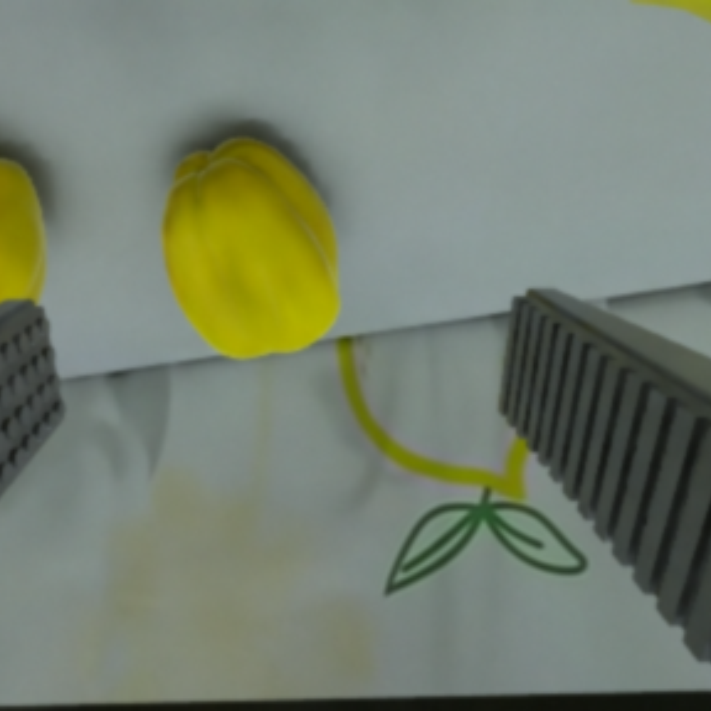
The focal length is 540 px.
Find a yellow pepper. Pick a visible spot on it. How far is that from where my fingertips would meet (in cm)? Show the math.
Where the fingertips would meet: at (282, 338), depth: about 10.6 cm
Yellow pepper: at (262, 292), depth: about 21.3 cm
Forward = object depth - fingertip depth = 21.3 - 10.6 = 10.7 cm
Right of the fingertips: about -0.9 cm
Down from the fingertips: about -2.1 cm
Total distance = sqrt(forward^2 + right^2 + down^2) = sqrt(10.7^2 + (-0.9)^2 + (-2.1)^2) = 10.9 cm
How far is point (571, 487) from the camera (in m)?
0.074
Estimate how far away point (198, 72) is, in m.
0.204
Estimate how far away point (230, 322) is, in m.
0.227
